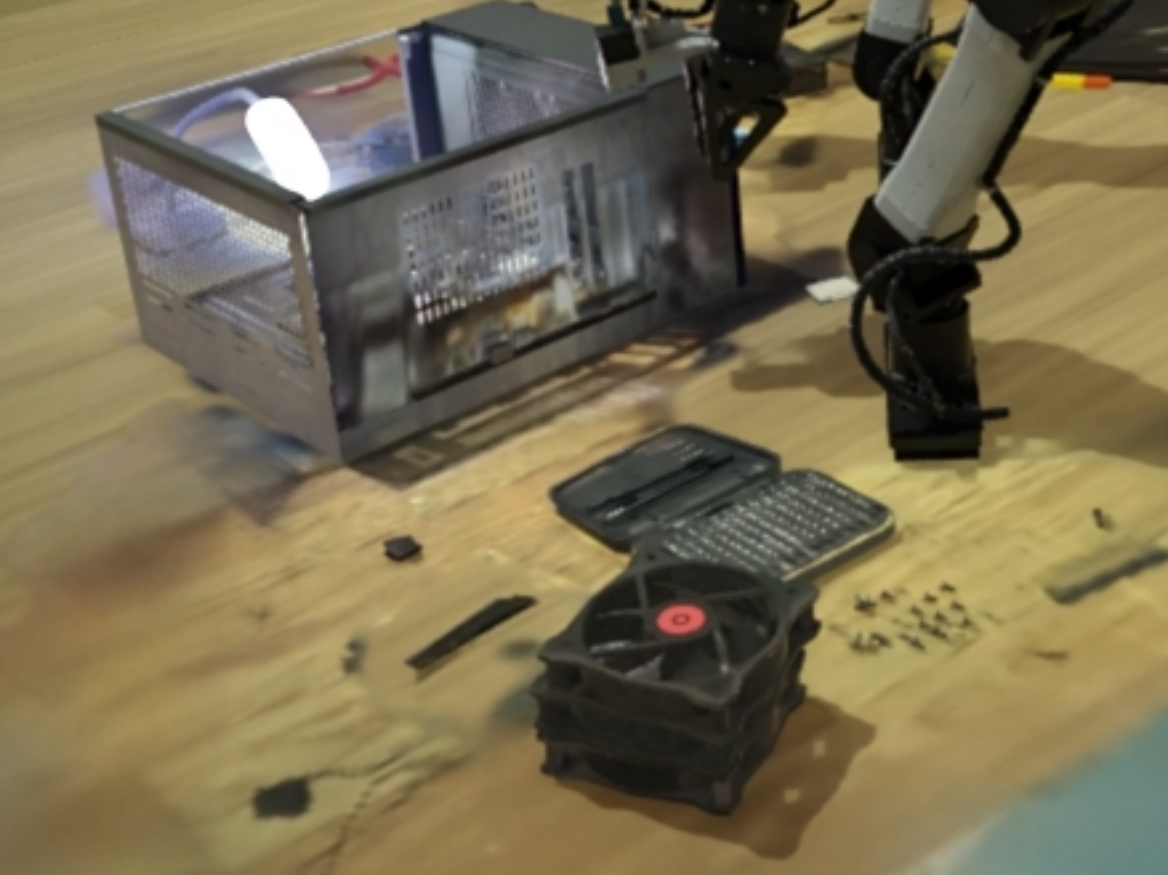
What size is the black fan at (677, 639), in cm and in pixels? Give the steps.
Real span ≈ 12.4 cm
Opposite edges: (580, 611), (787, 671)
Span in the image = √((787 - 580)² + (671 - 611)²) = 216 px
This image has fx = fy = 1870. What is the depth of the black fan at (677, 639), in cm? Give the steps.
Distance = focal length × real span / span in the image = 1870 × 12.4 / 216 = 107.4 cm
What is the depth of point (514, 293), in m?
1.489
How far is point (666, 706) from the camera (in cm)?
100.6
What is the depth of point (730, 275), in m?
1.654
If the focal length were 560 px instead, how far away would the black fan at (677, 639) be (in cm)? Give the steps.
Distance = focal length × real span / span in the image = 560 × 12.4 / 216 = 32.1 cm
